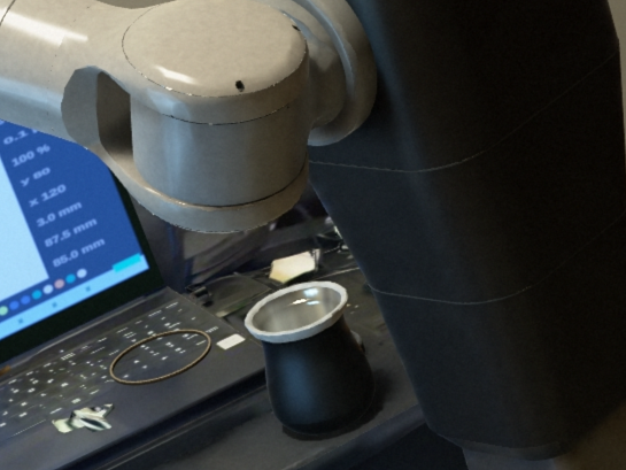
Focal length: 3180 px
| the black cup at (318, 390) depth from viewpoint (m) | 2.5 |
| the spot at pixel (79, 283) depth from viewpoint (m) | 2.7 |
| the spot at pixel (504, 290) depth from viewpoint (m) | 2.1 |
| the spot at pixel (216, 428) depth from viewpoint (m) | 2.5 |
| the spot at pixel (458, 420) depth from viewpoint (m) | 2.2 |
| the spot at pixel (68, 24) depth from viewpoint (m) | 2.0 |
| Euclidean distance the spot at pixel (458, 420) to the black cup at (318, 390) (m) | 0.3 |
